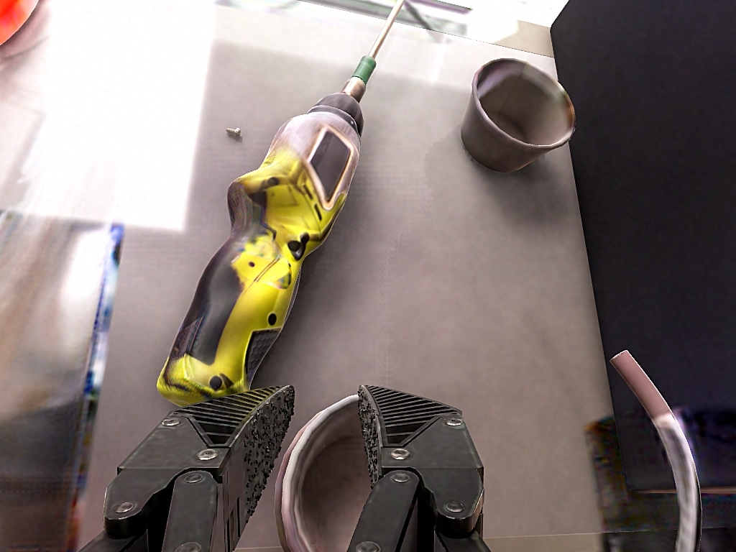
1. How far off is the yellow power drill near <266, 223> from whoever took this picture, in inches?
10.7
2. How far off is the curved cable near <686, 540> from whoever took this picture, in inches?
10.0
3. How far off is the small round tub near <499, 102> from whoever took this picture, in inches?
16.3
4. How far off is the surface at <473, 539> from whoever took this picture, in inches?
3.9
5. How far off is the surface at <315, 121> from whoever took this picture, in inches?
12.0
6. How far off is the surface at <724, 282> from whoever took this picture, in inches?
10.7
